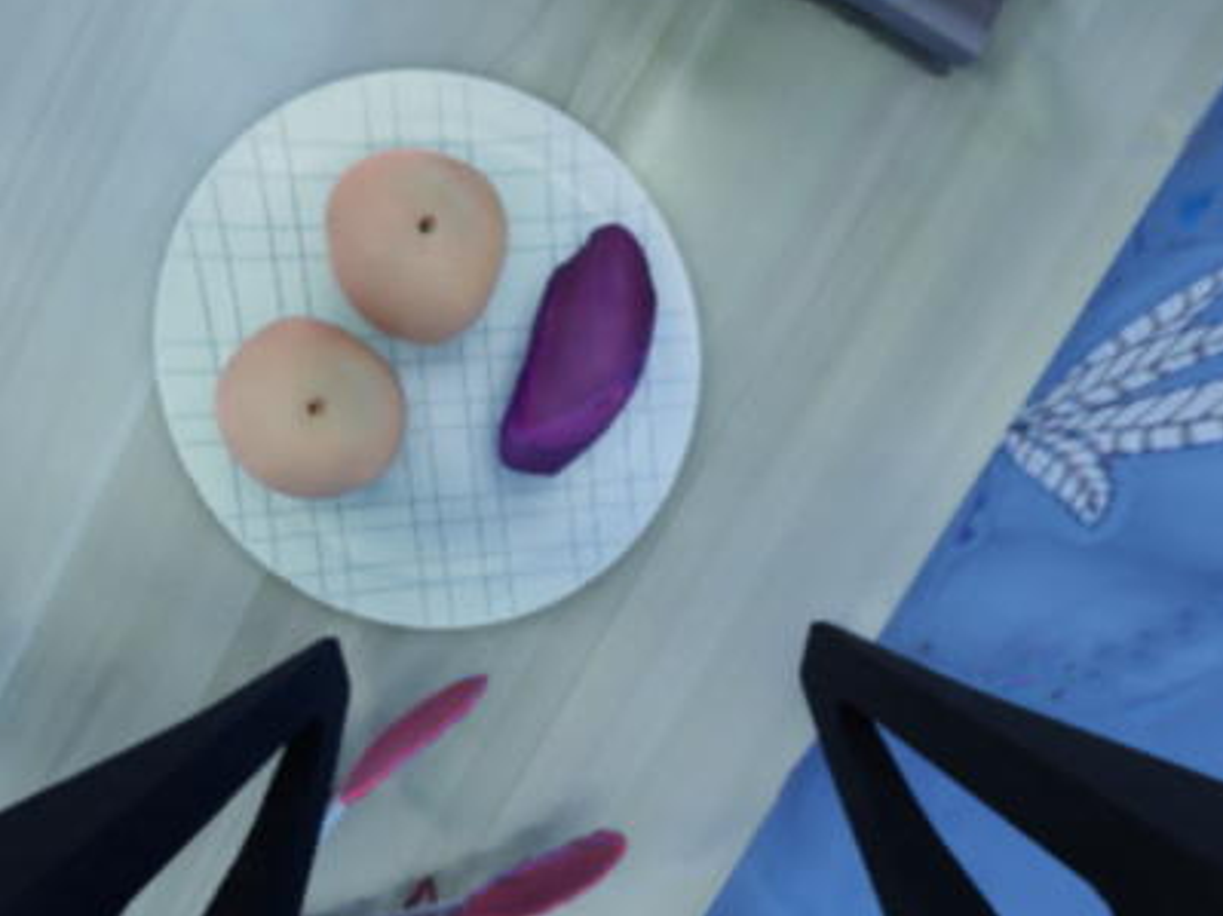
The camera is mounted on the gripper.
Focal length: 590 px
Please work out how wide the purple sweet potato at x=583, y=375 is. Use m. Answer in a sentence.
The span of the purple sweet potato at x=583, y=375 from edge to edge is 0.05 metres.

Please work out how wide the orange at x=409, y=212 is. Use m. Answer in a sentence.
The span of the orange at x=409, y=212 from edge to edge is 0.07 metres.

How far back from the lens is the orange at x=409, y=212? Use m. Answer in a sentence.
The orange at x=409, y=212 has a depth from the camera of 0.22 metres.

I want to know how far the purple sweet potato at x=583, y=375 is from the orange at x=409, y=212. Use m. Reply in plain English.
Straight-line distance, the purple sweet potato at x=583, y=375 to the orange at x=409, y=212: 0.09 metres.

